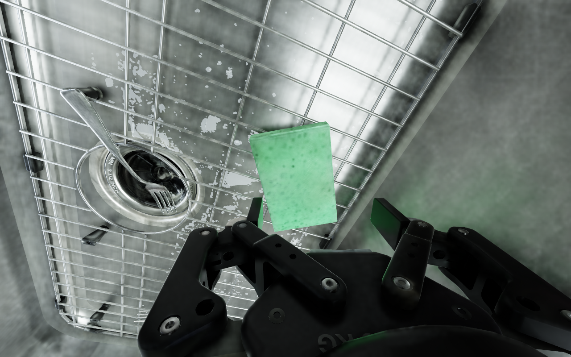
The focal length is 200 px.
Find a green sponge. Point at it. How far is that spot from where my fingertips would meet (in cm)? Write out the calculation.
Where the fingertips would meet: pixel (315, 201), depth ~ 17.1 cm
Green sponge: pixel (302, 172), depth ~ 20.8 cm
Forward = object depth - fingertip depth = 20.8 - 17.1 = 3.7 cm
Right of the fingertips ~ -0.7 cm
Down from the fingertips ~ -2.6 cm
Distance = sqrt(forward**2 + right**2 + down**2) = sqrt(3.7**2 + (-0.7)**2 + (-2.6)**2) = 4.6 cm
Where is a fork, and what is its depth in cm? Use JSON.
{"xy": [84, 108], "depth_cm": 17.9}
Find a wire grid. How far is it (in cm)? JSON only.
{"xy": [467, 20], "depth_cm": 16.6}
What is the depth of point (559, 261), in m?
0.099
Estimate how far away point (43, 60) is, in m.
0.187
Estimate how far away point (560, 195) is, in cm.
10.4
